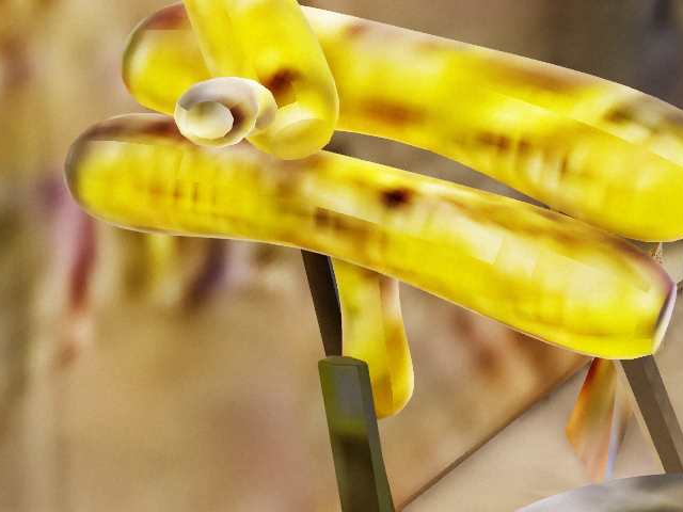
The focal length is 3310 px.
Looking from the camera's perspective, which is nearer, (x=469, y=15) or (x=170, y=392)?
(x=170, y=392)

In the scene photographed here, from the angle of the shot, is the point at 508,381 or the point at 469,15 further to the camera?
the point at 508,381

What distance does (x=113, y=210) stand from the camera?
0.64 m

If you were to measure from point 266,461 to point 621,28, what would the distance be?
176 mm

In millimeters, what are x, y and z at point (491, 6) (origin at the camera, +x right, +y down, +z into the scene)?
(39, -64, 853)

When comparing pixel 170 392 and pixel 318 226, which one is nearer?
pixel 318 226

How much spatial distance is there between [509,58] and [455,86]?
0.01 m

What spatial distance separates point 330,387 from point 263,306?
0.17 m

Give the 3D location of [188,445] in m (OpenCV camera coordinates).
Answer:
(-0.036, 0.045, 0.787)

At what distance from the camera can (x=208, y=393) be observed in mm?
789

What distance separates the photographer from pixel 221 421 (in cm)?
79.6

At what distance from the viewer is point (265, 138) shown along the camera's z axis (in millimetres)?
611

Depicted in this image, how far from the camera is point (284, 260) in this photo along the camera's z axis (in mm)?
802

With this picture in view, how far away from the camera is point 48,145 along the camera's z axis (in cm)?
71.8

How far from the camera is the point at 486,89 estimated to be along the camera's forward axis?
2.010 ft

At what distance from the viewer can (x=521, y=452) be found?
2.956ft

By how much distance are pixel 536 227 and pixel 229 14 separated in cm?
7.1
